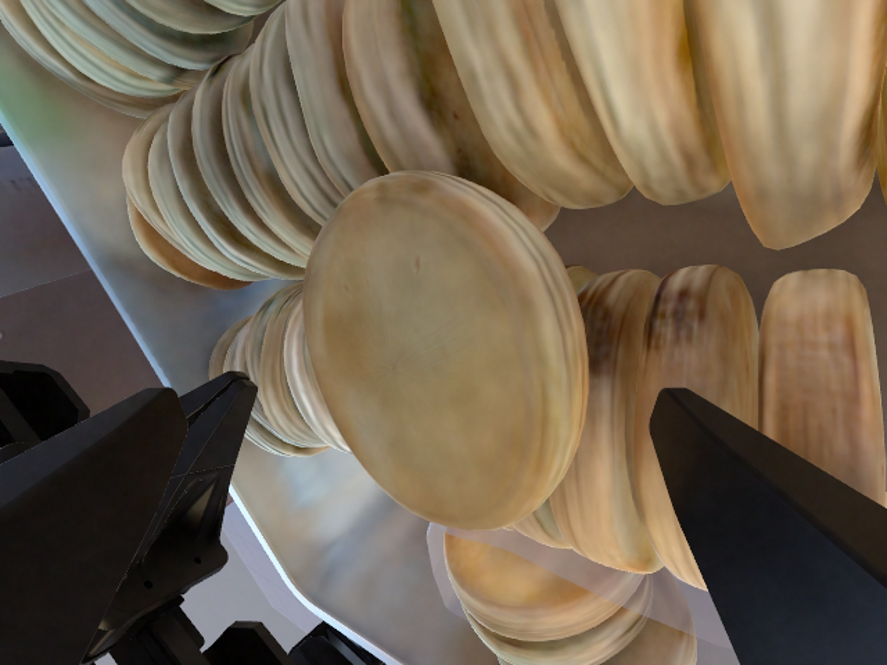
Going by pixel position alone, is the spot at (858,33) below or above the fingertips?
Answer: In the camera image, the spot at (858,33) is above the fingertips.
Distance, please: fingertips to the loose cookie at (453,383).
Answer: Close to 2.3 cm.
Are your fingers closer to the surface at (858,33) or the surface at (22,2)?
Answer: Should be the surface at (858,33).
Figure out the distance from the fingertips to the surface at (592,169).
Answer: About 7.6 cm from the surface at (592,169).
